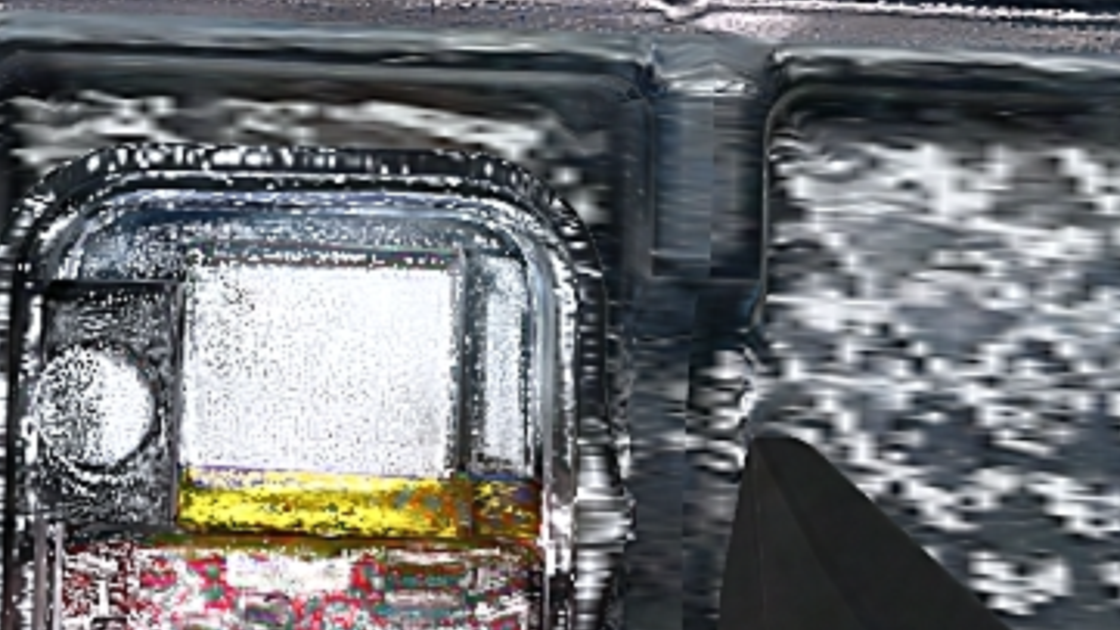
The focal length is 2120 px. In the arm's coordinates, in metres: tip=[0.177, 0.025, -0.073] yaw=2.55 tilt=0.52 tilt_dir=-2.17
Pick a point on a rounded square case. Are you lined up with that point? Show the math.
Rounded square case: pixel (277, 346)
Spot straight below the gripper: (345, 448)
Offset right in the image ≈ -0.004 m
Offset up in the image ≈ 0.007 m
Image right, in the arm's axes = (cos(yaw), sin(yaw)) = (cos(2.55), sin(2.55)) = (-0.830, 0.558)
Image up, in the arm's axes = (-sin(yaw), cos(yaw)) = (-0.558, -0.830)
Move = offset right × image right + offset up × image up = -0.004 × (-0.830, 0.558) + 0.007 × (-0.558, -0.830) = (-0.001, -0.008) m
Goal = tip + move = (0.177, 0.025) + (-0.001, -0.008) = (0.176, 0.017) m
Distance to move = √((-0.001)² + (-0.008)²) = 0.008 m
Lined up (within 0.02 m)? 0.008 < 0.02, so yes
